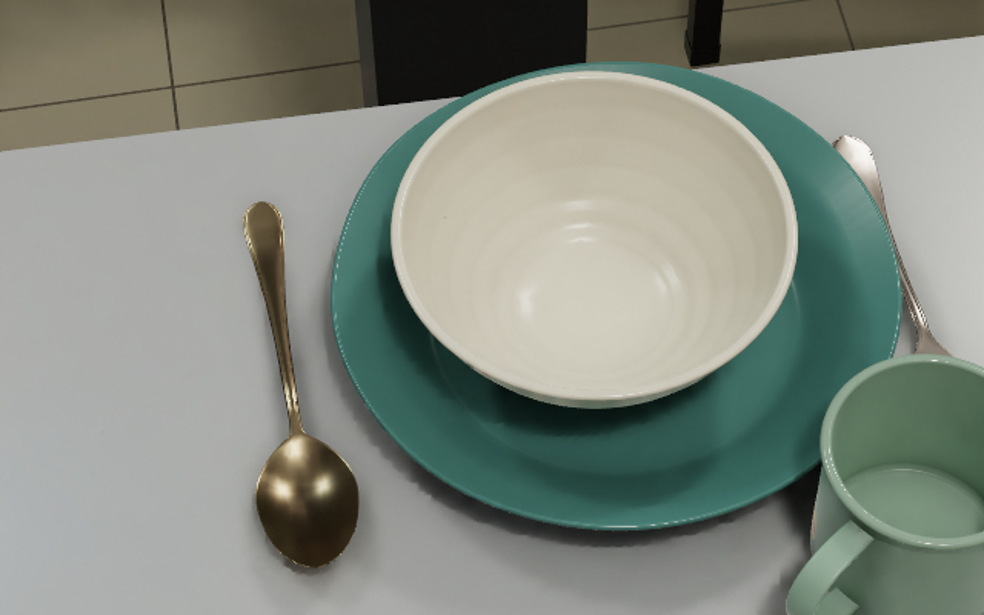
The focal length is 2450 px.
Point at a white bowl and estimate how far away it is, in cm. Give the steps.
Position in the image: (591, 297)
Edge pixels: (466, 107), (722, 364)
Size in pixels = √((722 - 466)² + (364 - 107)²) = 363 px
True size ≈ 15.9 cm
Distance = focal length · true size / size in pixels = 2450 · 15.9 / 363 = 107.3 cm
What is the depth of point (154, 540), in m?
1.029
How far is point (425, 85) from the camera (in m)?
1.615
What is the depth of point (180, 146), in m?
1.148
